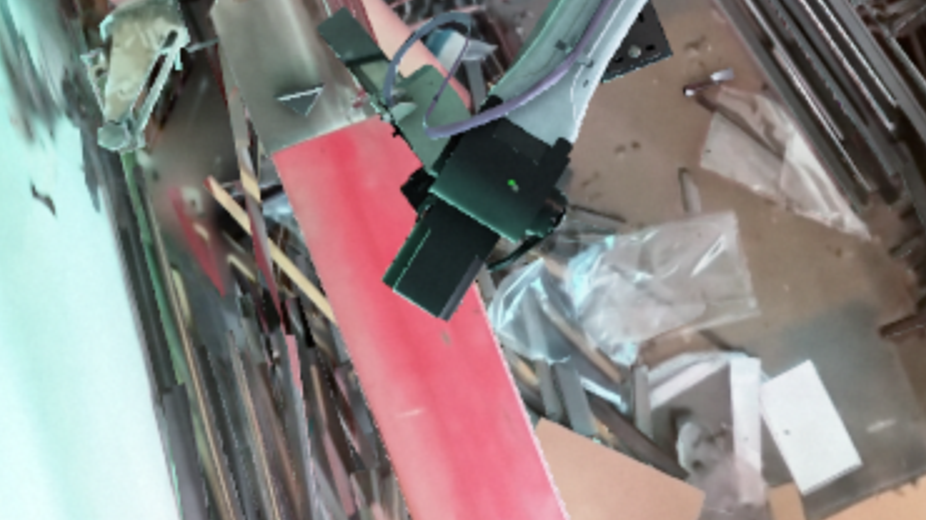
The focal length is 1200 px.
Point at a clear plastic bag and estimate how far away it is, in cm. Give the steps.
Position in the image: (631, 286)
Opposite edges: (575, 301), (740, 266)
Size in pixels = √((740 - 575)² + (301 - 266)²) = 169 px
True size ≈ 30.2 cm
Depth = focal length × true size / size in pixels = 1200 × 30.2 / 169 = 214.4 cm
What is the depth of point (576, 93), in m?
0.765
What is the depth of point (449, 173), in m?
0.756
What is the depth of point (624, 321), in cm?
207.4
